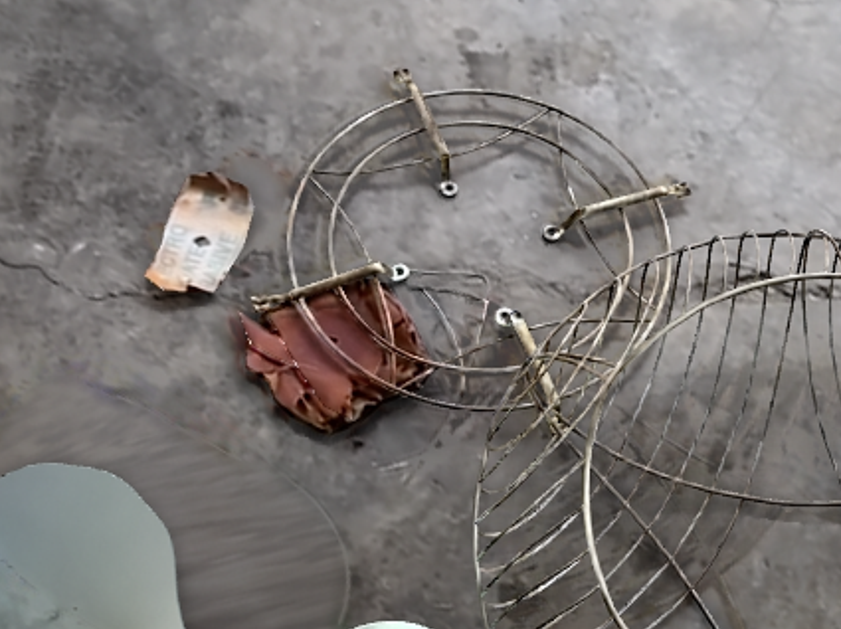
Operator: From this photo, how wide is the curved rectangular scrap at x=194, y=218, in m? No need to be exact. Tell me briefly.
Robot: Roughly 0.05m.
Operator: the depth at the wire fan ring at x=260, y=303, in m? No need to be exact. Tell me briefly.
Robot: About 1.14m.
